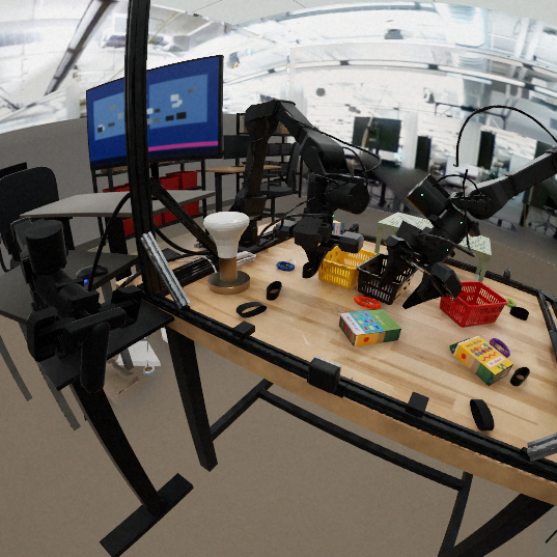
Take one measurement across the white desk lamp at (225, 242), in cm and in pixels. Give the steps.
Physical size ≈ 18.1 cm
Edges: (225, 211), (227, 294)
Size in pixels = √((227 − 225)² + (294 − 211)²) = 83 px
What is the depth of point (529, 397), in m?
0.416
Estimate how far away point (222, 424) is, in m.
1.065
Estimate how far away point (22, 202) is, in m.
1.398
